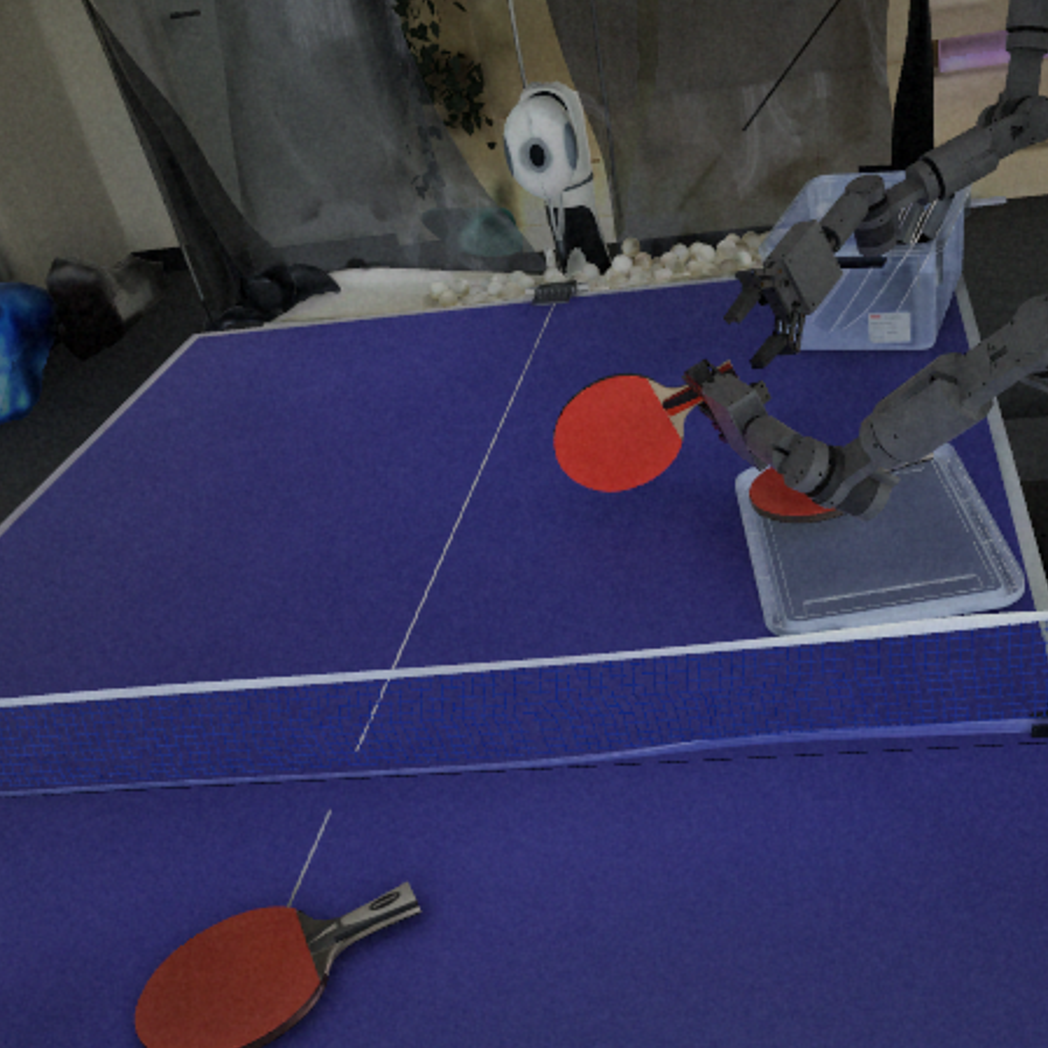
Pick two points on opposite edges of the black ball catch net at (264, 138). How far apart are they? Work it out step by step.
Real span ≈ 55.5 cm
Opposite edges: (155, 179), (422, 79)
Span in pixels = √((422 − 155)² + (179 − 79)²) = 285 px
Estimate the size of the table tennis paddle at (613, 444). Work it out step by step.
Real span ≈ 16.9 cm
Opposite edges: (593, 490), (644, 376)
Span in pixels = √((644 − 593)² + (490 − 376)²) = 125 px
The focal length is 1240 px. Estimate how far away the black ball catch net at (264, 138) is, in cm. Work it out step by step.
Distance = focal length × real span / span in pixels = 1240 × 55.5 / 285 = 241.5 cm
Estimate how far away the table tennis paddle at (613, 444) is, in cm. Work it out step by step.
Distance = focal length × real span / span in pixels = 1240 × 16.9 / 125 = 167.6 cm
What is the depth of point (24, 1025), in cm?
109.6
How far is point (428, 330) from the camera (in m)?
2.358
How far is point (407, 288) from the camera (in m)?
2.693
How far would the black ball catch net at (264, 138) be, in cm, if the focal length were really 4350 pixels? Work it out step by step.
Distance = focal length × real span / span in pixels = 4350 × 55.5 / 285 = 847.1 cm
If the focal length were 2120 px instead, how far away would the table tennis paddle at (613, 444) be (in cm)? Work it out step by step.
Distance = focal length × real span / span in pixels = 2120 × 16.9 / 125 = 286.6 cm
